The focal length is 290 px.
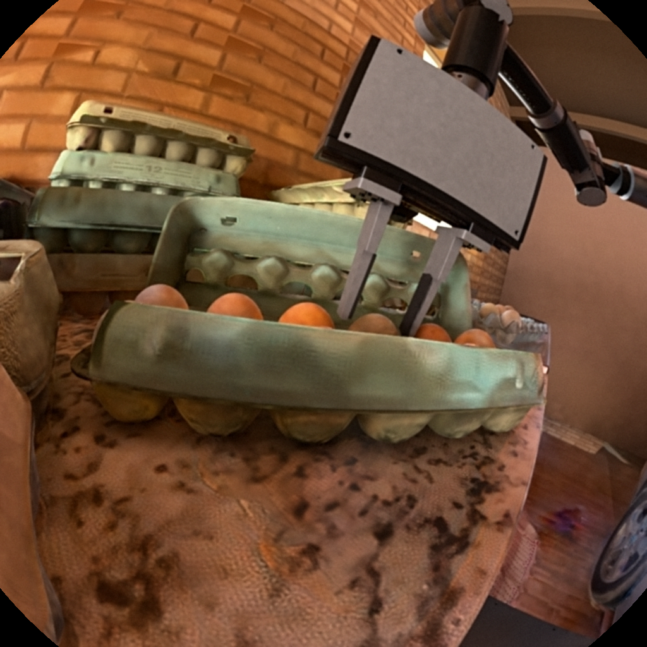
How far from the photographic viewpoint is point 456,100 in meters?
0.124

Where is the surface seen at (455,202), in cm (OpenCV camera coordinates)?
(7.9, -7.3, 15.0)

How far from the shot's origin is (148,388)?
10.0 cm

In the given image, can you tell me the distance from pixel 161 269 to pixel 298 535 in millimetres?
216

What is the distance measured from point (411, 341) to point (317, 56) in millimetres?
749

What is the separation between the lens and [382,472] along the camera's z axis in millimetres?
129

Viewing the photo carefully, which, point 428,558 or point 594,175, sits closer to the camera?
point 428,558

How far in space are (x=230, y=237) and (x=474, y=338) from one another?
23.8 centimetres

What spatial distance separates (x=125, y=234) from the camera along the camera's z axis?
9.30 inches

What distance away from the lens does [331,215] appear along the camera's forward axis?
0.249 metres

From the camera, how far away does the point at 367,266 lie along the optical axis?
0.567ft

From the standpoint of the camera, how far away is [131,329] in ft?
0.336

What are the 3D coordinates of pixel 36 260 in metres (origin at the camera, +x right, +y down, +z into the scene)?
(-0.152, -0.033, 0.096)

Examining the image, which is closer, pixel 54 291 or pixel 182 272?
pixel 54 291

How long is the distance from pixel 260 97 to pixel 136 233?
1.408ft

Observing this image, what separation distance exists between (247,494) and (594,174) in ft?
1.763

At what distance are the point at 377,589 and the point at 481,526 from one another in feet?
0.199

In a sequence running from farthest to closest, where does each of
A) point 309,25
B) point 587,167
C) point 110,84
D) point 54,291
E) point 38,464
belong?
point 309,25 > point 110,84 > point 587,167 > point 54,291 > point 38,464

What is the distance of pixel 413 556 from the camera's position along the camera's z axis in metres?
0.081

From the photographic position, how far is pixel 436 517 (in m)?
0.101

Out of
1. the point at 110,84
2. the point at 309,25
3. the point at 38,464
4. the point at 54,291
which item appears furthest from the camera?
the point at 309,25

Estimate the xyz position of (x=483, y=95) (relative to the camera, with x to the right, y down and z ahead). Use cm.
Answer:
(10.6, -15.1, 12.7)

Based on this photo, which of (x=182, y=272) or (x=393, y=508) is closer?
(x=393, y=508)
